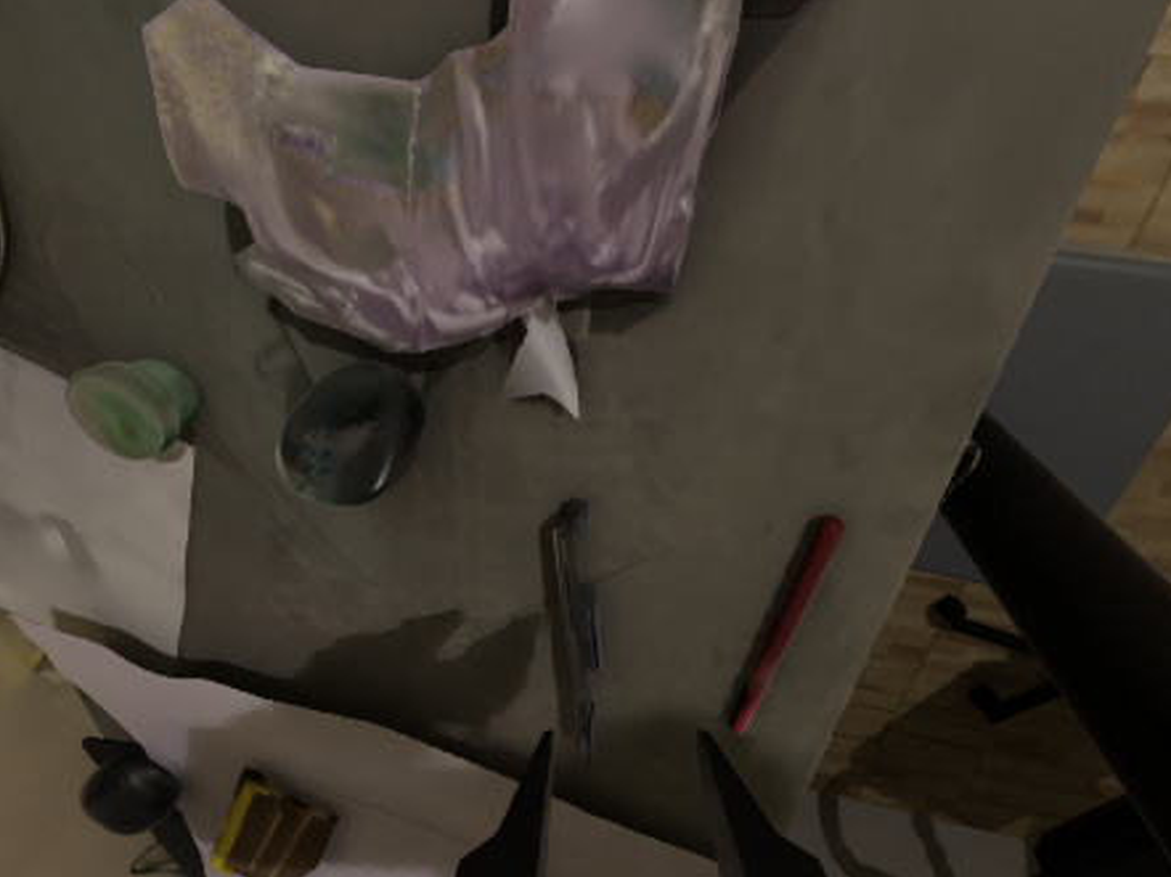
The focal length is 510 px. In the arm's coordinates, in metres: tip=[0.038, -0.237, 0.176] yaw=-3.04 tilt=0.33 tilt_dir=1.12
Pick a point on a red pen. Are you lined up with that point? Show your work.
Red pen: at (801, 594)
Going straight down, the gripper lands at: (653, 486)
Error right in the image: about 0.060 m
Error up in the image: about -0.038 m
Image right, in the arm's axes = (cos(yaw), sin(yaw)) = (cos(-3.04), sin(-3.04)) = (-0.995, -0.101)
Image up, in the arm's axes = (-sin(yaw), cos(yaw)) = (0.101, -0.995)
Move = error right * image right + error up * image up = 0.060 * (-0.995, -0.101) + (-0.038) * (0.101, -0.995) = (-0.064, 0.032) m
New position = tip + move = (0.038, -0.237) + (-0.064, 0.032) = (-0.026, -0.205) m
Distance to move = sqrt((-0.064)^2 + 0.032^2) = 0.072 m
Lined up (within 0.02 m)? 0.072 >= 0.02, so no
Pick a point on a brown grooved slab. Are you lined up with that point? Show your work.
Brown grooved slab: at (276, 822)
Going straight down, the gripper lands at: (653, 486)
Error right in the image: about -0.252 m
Error up in the image: about -0.317 m
Image right, in the arm's axes = (cos(yaw), sin(yaw)) = (cos(-3.04), sin(-3.04)) = (-0.995, -0.101)
Image up, in the arm's axes = (-sin(yaw), cos(yaw)) = (0.101, -0.995)
Move = error right * image right + error up * image up = -0.252 * (-0.995, -0.101) + (-0.317) * (0.101, -0.995) = (0.219, 0.341) m
New position = tip + move = (0.038, -0.237) + (0.219, 0.341) = (0.257, 0.104) m
Distance to move = sqrt(0.219^2 + 0.341^2) = 0.405 m
Lined up (within 0.02 m)? 0.405 >= 0.02, so no
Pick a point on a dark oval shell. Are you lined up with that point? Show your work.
Dark oval shell: at (332, 467)
Going straight down, the gripper lands at: (653, 486)
Error right in the image: about -0.109 m
Error up in the image: about 0.023 m
Image right, in the arm's axes = (cos(yaw), sin(yaw)) = (cos(-3.04), sin(-3.04)) = (-0.995, -0.101)
Image up, in the arm's axes = (-sin(yaw), cos(yaw)) = (0.101, -0.995)
Move = error right * image right + error up * image up = -0.109 * (-0.995, -0.101) + 0.023 * (0.101, -0.995) = (0.111, -0.012) m
New position = tip + move = (0.038, -0.237) + (0.111, -0.012) = (0.149, -0.249) m
Distance to move = sqrt(0.111^2 + (-0.012)^2) = 0.112 m
Lined up (within 0.02 m)? 0.112 >= 0.02, so no
